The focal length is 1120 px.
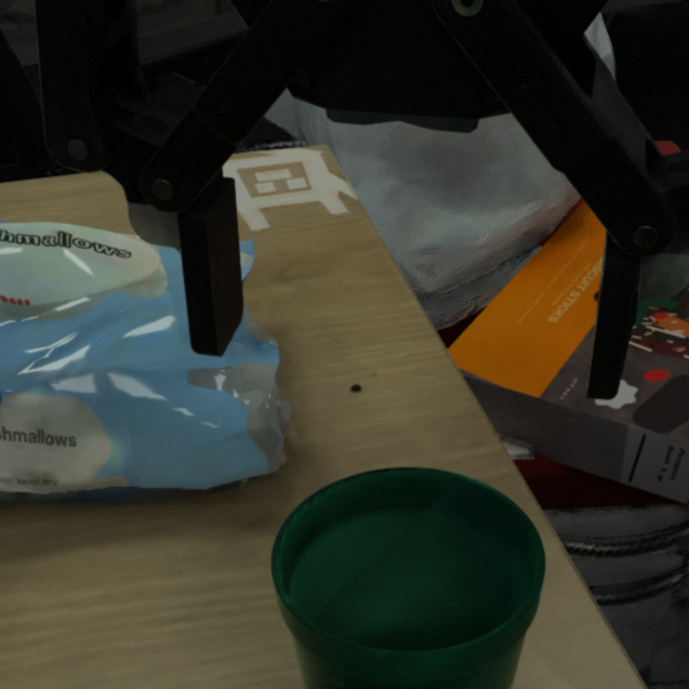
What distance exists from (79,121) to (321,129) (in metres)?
0.713

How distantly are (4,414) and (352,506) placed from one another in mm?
159

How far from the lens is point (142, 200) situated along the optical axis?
9.92 inches

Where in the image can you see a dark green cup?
[409,609]

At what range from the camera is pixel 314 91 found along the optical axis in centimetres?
22.7

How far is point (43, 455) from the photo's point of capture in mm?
431

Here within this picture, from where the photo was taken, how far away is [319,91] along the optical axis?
22.7 cm

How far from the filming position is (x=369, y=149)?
2.904ft

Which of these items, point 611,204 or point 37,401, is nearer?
point 611,204

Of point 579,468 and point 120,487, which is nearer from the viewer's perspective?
point 120,487

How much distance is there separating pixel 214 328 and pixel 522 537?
4.42 inches

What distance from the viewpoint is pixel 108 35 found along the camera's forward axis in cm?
23.8

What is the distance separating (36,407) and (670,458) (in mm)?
439

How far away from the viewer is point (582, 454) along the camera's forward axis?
0.749 m

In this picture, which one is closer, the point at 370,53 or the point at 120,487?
the point at 370,53

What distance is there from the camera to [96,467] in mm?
435

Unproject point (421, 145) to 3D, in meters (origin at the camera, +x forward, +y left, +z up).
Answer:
(0.899, -0.061, 0.155)

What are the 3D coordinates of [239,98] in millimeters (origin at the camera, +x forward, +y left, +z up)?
(224, 20, 47)
